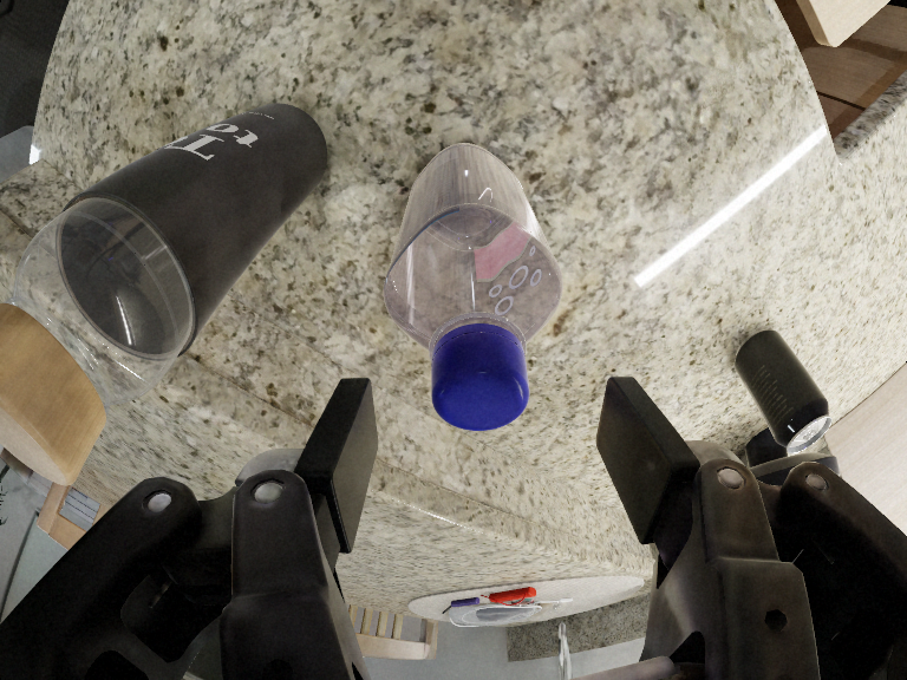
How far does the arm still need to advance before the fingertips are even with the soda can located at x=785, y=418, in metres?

~0.12 m

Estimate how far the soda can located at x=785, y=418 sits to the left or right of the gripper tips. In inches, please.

11 in to the right

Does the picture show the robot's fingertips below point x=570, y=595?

no

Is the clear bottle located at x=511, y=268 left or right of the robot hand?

right

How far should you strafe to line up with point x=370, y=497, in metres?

0.07 m to the left

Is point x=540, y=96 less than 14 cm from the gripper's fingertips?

no

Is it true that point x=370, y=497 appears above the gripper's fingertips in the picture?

no

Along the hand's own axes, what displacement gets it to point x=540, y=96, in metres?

0.04 m to the right / 0.12 m up / 0.16 m forward

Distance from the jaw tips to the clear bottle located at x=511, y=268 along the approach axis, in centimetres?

~4 cm

